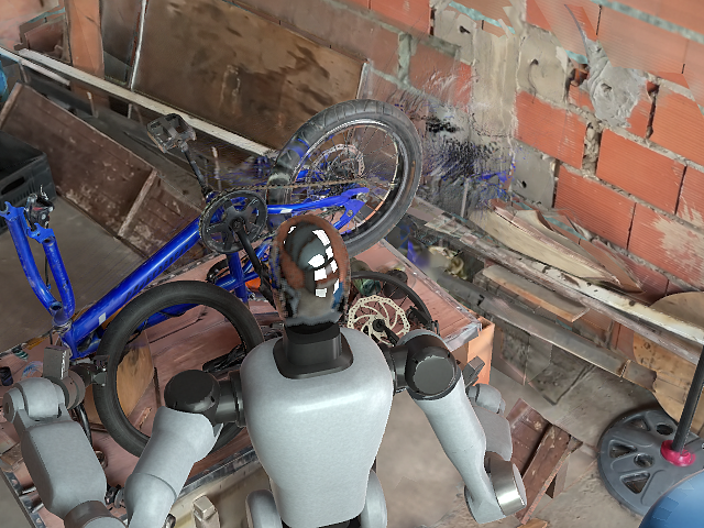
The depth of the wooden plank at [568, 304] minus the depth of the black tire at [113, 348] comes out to 1.27 metres.
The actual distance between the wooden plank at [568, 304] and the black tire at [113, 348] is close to 1.74 metres.
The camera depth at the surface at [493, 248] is 3.78 metres.
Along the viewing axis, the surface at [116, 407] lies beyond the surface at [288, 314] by 0.47 metres.
